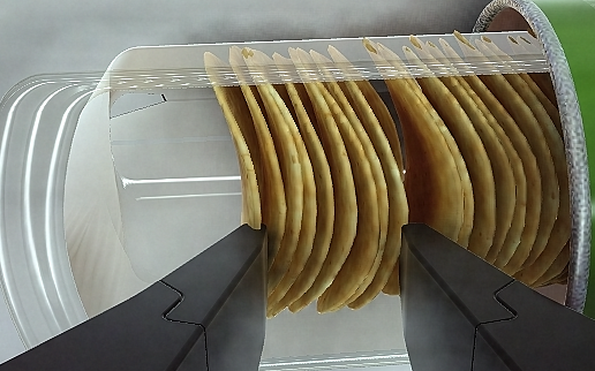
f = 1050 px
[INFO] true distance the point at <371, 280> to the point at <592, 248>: 4 centimeters.
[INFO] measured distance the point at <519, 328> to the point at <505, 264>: 6 centimeters.
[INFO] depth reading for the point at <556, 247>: 18 centimeters.
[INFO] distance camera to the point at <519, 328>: 12 centimeters.
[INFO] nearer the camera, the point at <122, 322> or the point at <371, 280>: The point at <122, 322>.
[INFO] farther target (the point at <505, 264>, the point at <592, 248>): The point at <505, 264>.
